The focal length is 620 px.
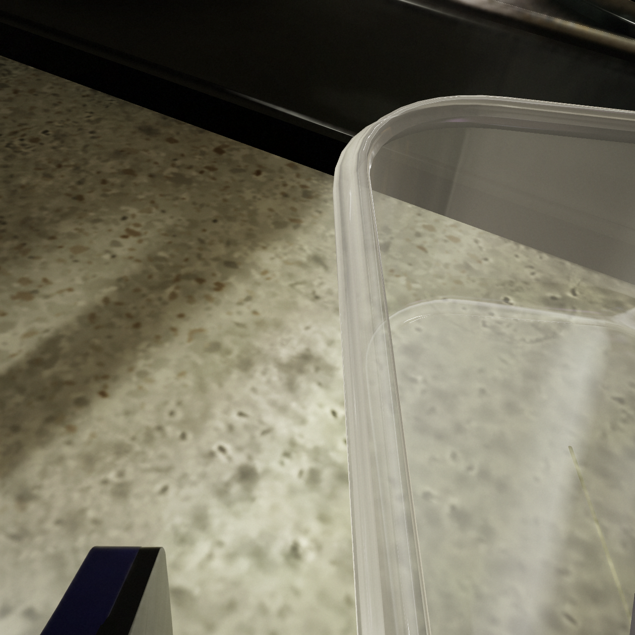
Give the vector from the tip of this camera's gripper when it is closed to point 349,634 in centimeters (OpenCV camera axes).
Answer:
(-0.4, 2.8, 4.5)

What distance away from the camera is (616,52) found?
0.560 ft

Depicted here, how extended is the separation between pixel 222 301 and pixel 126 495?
0.209 feet

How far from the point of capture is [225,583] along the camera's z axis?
0.12 metres

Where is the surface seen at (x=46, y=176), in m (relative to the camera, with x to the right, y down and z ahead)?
(-0.092, -0.048, 0.210)

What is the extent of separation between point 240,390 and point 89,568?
0.10 metres

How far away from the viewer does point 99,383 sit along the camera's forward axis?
0.15 m

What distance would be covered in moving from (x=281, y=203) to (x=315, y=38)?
5.4 centimetres

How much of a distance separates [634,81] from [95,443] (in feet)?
0.56

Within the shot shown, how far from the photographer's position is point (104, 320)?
0.550 feet

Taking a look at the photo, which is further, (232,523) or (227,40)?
(227,40)

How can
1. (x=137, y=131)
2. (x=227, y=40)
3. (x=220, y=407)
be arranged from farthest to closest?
1. (x=137, y=131)
2. (x=227, y=40)
3. (x=220, y=407)

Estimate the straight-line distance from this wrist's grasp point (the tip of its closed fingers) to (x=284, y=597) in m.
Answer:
0.06

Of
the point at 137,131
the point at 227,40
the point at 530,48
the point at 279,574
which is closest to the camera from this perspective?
the point at 279,574

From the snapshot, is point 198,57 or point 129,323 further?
point 198,57

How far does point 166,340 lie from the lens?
0.17 m

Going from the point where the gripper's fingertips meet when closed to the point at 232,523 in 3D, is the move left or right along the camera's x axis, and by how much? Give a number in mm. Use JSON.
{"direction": "left", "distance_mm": 28}

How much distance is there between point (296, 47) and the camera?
8.13 inches

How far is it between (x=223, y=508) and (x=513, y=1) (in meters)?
0.20

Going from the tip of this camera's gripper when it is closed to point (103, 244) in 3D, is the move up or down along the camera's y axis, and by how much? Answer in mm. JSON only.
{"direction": "up", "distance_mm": 56}

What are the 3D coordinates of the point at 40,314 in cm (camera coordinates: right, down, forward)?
(-7.4, -0.1, 16.7)

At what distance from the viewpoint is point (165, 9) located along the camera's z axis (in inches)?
8.60

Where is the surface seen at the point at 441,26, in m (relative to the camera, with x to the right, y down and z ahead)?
(0.037, -0.086, 0.183)

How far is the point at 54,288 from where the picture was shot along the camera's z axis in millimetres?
174

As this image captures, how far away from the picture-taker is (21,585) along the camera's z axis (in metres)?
0.12

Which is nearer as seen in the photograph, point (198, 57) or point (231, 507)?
point (231, 507)

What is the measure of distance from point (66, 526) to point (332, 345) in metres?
0.08
